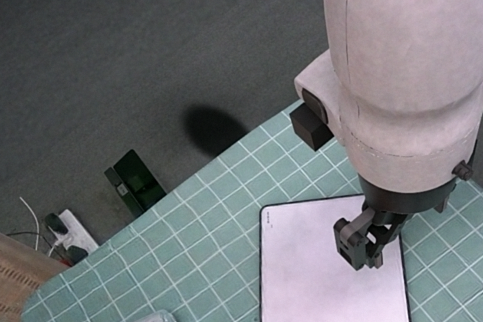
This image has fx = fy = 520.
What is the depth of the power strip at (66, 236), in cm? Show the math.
Actual size: about 10.7 cm
Opposite edges: (56, 245), (81, 224)
Size in the image = sqrt((81 - 56)^2 + (245 - 224)^2) = 33 px
Depth = focal length * actual size / size in the image = 520 * 10.7 / 33 = 168.6 cm
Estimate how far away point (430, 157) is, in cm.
30.2
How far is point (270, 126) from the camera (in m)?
0.94
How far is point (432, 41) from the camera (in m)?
0.22
